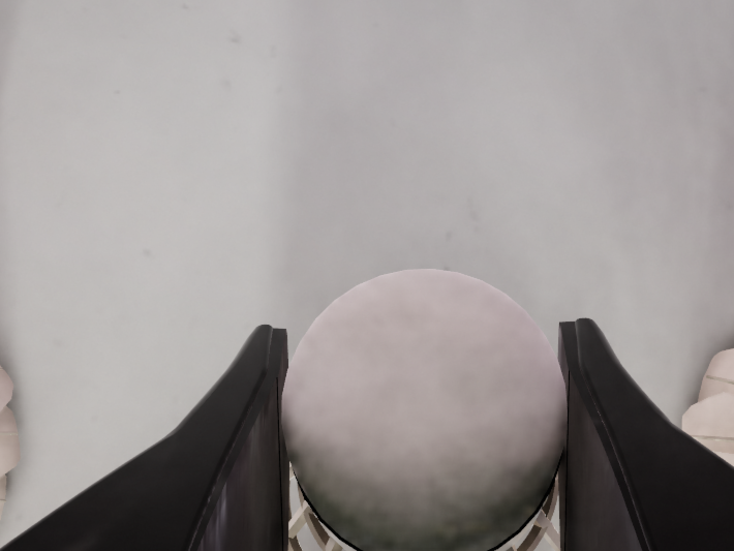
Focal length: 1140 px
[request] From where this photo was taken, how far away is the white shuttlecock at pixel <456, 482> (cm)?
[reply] 9.2 cm.
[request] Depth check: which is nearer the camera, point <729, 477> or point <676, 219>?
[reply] Point <729, 477>.
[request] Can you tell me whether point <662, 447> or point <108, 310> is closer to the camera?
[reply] Point <662, 447>.
